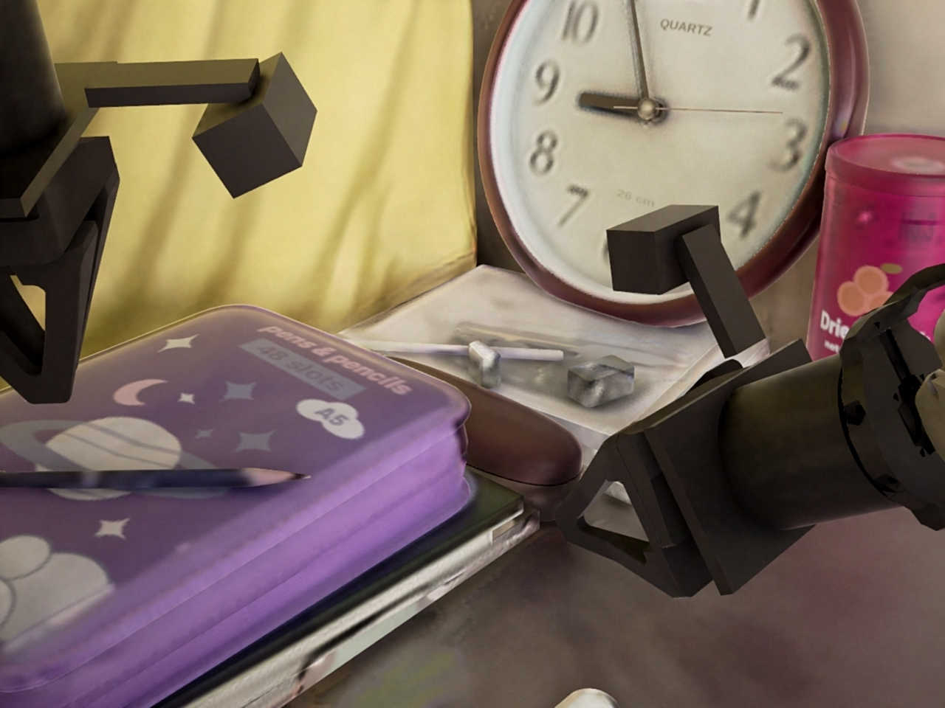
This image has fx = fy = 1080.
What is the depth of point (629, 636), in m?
0.451
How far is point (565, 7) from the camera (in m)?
0.705
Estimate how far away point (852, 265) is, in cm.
54.3
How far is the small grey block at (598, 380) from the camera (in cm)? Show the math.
Physical size ≈ 3.7 cm
Endpoints: (567, 391), (634, 369)
Apparent size = sqrt((634 - 567)^2 + (391 - 369)^2) = 71 px
Depth = focal length * physical size / apparent size = 1080 * 3.7 / 71 = 56.3 cm
